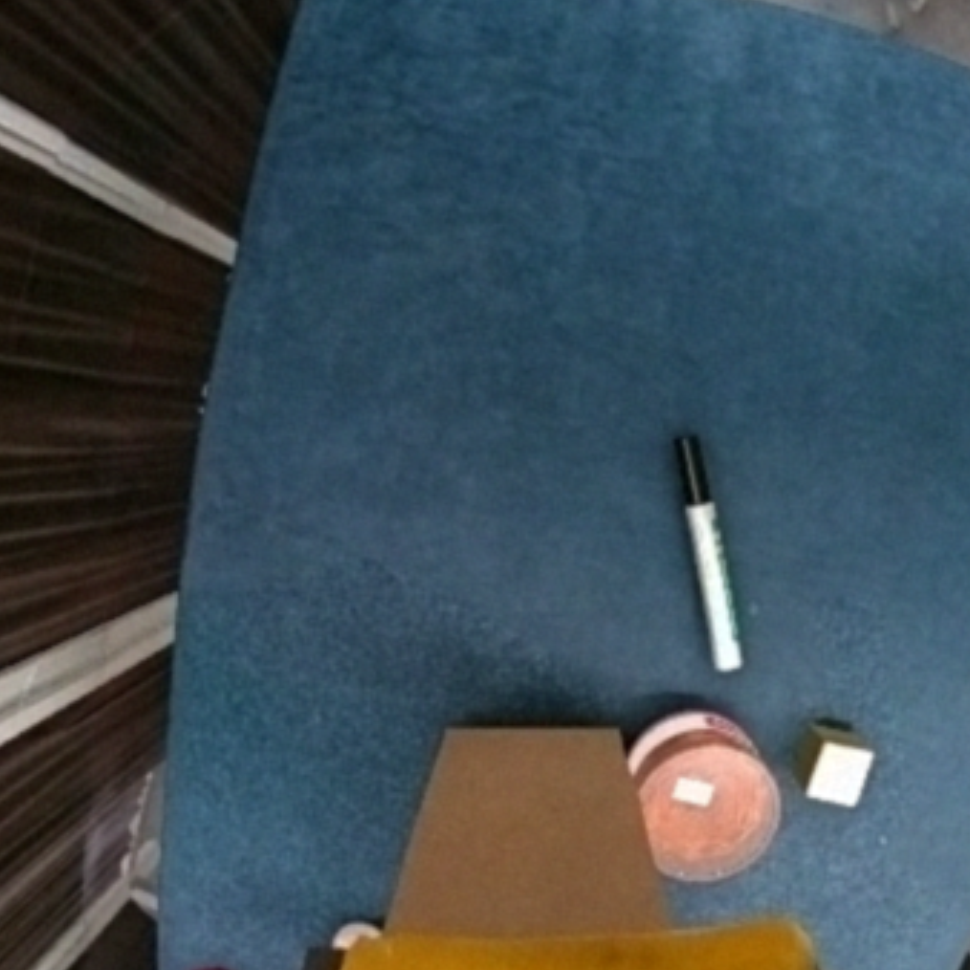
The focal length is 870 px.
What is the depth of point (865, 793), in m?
0.52
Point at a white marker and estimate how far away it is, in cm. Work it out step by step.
Location: (730, 655)
Endpoints: (699, 505), (729, 667)
Size in pixels = √((729 - 699)² + (667 - 505)²) = 165 px
True size ≈ 9.6 cm
Depth = focal length × true size / size in pixels = 870 × 9.6 / 165 = 50.6 cm
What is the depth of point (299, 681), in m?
0.53
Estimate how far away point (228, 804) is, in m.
0.55
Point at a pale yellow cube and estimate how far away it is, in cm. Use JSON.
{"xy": [836, 770], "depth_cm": 48.4}
